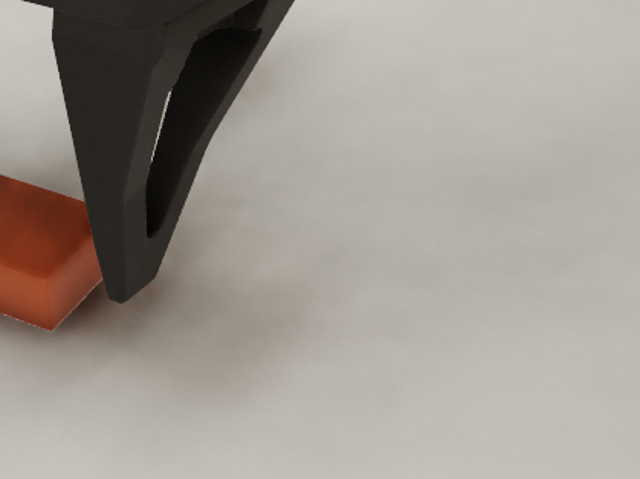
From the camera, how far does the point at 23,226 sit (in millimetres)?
338

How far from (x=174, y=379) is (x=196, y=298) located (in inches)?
1.06

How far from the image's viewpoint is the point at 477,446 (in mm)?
309

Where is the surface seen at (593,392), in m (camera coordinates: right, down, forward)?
(0.056, 0.032, 0.322)

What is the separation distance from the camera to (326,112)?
0.404 m

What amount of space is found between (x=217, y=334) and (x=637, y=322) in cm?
9.2

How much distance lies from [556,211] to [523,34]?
84 millimetres

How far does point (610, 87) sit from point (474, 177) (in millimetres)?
58

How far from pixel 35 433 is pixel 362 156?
0.122 m

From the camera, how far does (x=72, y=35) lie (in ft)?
0.847

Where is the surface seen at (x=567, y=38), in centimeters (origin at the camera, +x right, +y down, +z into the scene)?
(7.0, -5.7, 43.5)

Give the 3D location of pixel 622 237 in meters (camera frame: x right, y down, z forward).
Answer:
(0.071, -0.001, 0.363)

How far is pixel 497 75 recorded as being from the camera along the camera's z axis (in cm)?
42.0

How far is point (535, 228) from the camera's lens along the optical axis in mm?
366

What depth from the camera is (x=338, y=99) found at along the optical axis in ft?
1.342

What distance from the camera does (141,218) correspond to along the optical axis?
30.3cm

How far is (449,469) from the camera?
0.996 feet

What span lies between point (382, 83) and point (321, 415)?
0.426 feet
